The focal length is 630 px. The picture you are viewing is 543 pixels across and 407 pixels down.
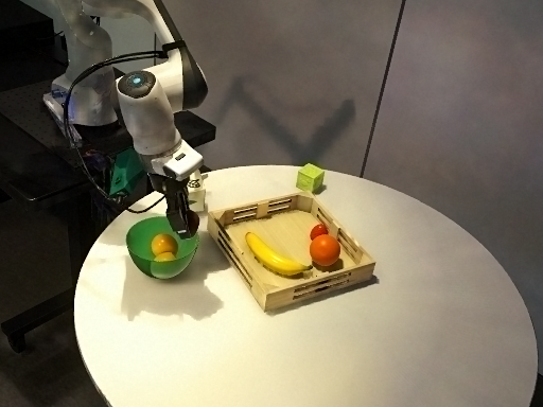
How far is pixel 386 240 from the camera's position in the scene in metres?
1.582

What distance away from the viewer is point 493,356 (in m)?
1.301

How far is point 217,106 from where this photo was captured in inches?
113.60

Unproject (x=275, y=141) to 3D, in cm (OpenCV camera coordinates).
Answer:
(1.6, -26.6, 271.9)

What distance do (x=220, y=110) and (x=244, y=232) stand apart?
1449mm

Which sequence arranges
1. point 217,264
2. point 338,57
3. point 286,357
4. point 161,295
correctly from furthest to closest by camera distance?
1. point 338,57
2. point 217,264
3. point 161,295
4. point 286,357

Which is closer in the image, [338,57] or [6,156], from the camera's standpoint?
[6,156]

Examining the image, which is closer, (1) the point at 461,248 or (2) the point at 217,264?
(2) the point at 217,264

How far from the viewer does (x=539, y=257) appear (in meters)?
2.076

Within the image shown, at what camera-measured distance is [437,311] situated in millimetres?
1393

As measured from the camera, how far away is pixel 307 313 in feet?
4.408

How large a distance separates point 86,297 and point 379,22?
1.396m

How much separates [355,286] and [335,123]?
114.5 cm

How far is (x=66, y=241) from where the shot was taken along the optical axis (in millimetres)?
2572

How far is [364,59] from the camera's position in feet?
7.419

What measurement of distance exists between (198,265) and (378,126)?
1.138 m

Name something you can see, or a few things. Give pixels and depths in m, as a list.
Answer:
- orange fruit (322, 249): 1.423 m
- light green cube (313, 183): 1.685 m
- yellow orange peach (168, 243): 1.389 m
- yellow banana (265, 258): 1.423 m

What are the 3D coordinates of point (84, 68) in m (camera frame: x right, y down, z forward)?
(-0.474, -0.343, 1.628)
